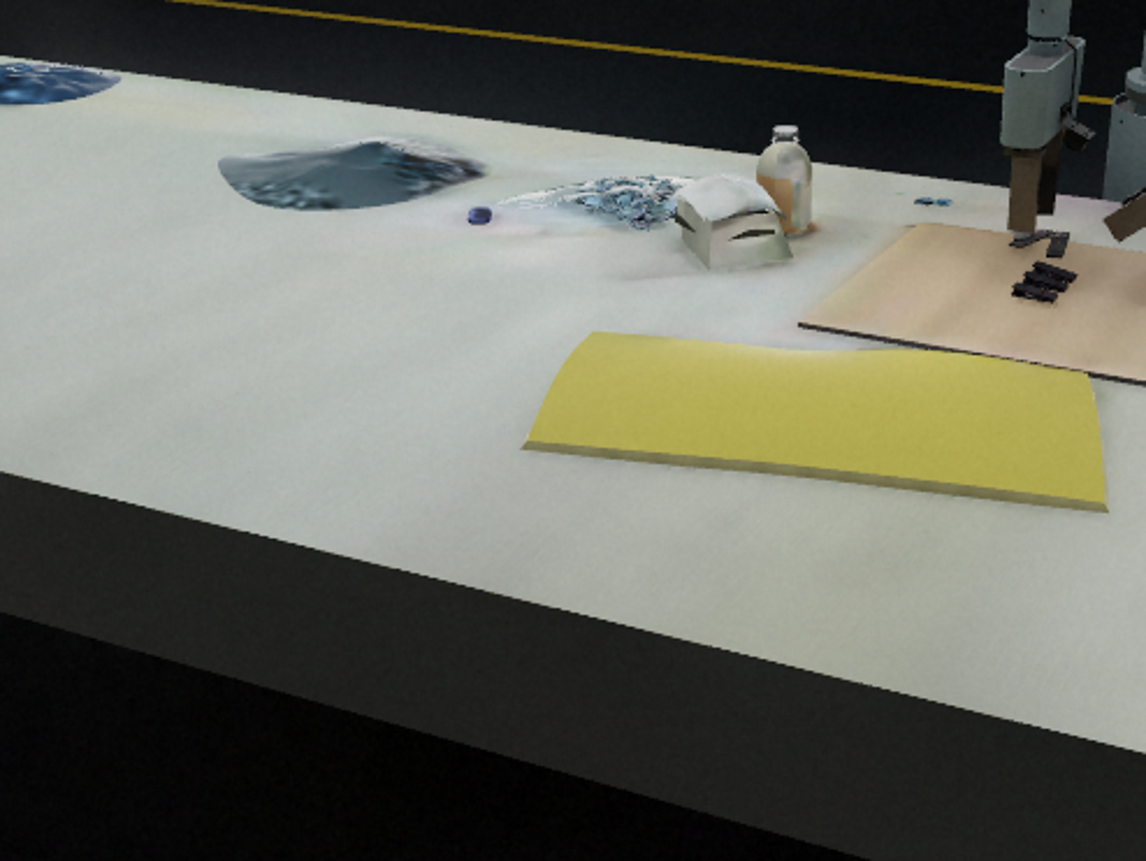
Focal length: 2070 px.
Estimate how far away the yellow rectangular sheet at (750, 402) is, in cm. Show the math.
Physical size ≈ 51.8 cm
Endpoints: (552, 381), (1103, 440)
Size in the image = √((1103 − 552)² + (440 − 381)²) = 554 px
Distance from the camera = focal length × physical size ÷ size in the image = 2070 × 51.8 ÷ 554 = 193.5 cm
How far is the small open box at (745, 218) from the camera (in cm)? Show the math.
Physical size ≈ 11.7 cm
Endpoints: (682, 231), (781, 212)
Size in the image = √((781 − 682)² + (231 − 212)²) = 101 px
Distance from the camera = focal length × physical size ÷ size in the image = 2070 × 11.7 ÷ 101 = 239.8 cm
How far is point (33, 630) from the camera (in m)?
3.17
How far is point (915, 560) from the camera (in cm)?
168.1
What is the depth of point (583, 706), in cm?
164.2
